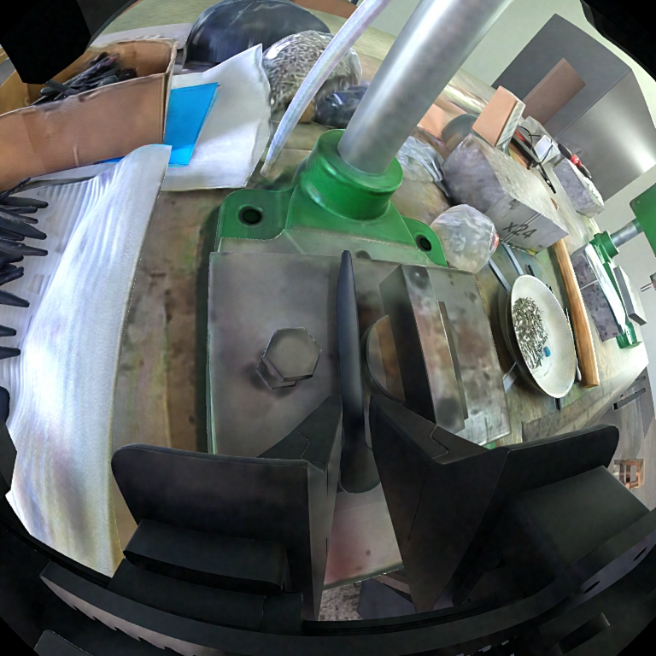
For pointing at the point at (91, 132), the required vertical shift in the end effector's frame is up.
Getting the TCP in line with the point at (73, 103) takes 16.4 cm to the left and 16.3 cm up.
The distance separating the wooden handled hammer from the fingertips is 33.5 cm.
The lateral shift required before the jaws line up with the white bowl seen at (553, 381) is 21.1 cm to the right.
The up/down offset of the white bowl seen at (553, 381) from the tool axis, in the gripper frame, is 5.2 cm down.
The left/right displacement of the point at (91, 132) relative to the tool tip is 16.7 cm to the left.
